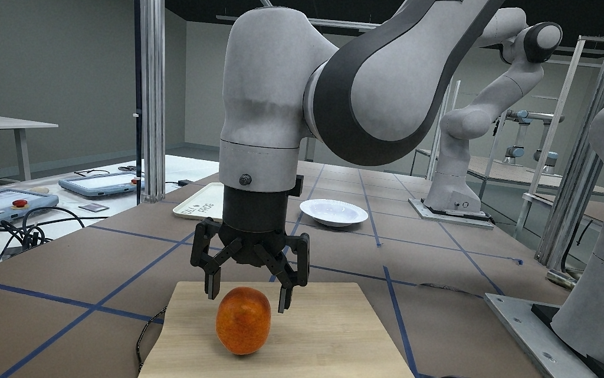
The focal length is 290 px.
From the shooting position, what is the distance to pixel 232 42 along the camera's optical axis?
0.275 meters

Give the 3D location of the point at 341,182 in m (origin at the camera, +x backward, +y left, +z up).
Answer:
(-1.519, -0.206, 0.033)

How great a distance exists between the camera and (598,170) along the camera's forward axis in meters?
0.698

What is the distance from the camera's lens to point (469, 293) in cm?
60.4

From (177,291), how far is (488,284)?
65.7 centimetres

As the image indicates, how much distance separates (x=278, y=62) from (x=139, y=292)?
44.4 centimetres

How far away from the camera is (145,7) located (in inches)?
30.39

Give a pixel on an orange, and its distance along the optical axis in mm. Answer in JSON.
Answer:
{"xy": [241, 323], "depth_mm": 349}

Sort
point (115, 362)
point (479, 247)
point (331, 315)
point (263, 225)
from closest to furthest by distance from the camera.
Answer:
point (263, 225) < point (115, 362) < point (331, 315) < point (479, 247)

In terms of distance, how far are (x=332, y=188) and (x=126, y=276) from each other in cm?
97.7

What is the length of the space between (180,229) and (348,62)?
2.195 feet

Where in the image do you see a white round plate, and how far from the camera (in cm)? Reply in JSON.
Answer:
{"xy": [337, 212], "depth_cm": 99.5}

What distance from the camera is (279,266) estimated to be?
1.122 feet

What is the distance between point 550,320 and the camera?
0.496 m

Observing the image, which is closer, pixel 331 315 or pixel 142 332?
pixel 142 332

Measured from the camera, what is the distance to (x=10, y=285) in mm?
468

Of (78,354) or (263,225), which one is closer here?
(263,225)

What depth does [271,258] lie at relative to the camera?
338mm

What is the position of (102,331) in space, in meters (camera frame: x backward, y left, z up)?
(-0.400, 0.277, -0.197)
